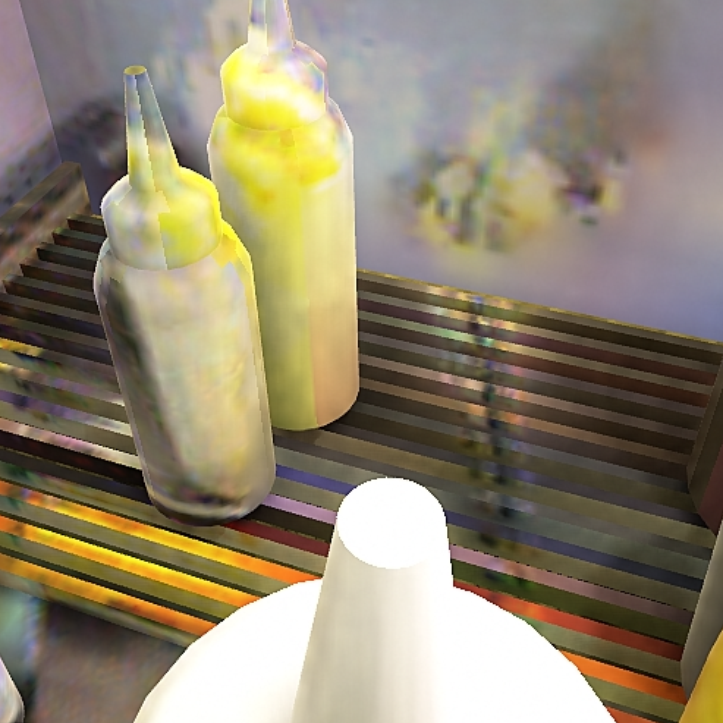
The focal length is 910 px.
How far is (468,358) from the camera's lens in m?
0.428

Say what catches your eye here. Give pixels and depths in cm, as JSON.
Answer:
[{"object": "squeeze bottle", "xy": [188, 326], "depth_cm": 28.5}]

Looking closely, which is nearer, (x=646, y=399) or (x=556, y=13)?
(x=646, y=399)

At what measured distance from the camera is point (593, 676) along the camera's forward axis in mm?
313

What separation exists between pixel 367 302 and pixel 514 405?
0.097 meters

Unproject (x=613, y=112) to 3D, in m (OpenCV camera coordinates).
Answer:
(0.147, -0.145, 0.528)

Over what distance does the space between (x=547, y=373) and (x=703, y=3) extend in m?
0.217

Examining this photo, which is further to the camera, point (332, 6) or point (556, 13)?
point (332, 6)

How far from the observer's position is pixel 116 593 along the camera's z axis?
1.113 feet

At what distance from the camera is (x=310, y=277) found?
0.335 metres

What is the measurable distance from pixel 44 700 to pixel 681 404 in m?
0.282

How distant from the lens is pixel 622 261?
59.3 centimetres

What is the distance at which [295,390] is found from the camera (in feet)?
1.223

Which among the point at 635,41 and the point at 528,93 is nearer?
the point at 635,41

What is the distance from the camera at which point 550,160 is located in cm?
56.2

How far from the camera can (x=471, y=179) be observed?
0.591 m

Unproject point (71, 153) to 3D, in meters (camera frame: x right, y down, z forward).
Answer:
(-0.223, -0.160, 0.696)

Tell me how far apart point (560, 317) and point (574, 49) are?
0.169 meters
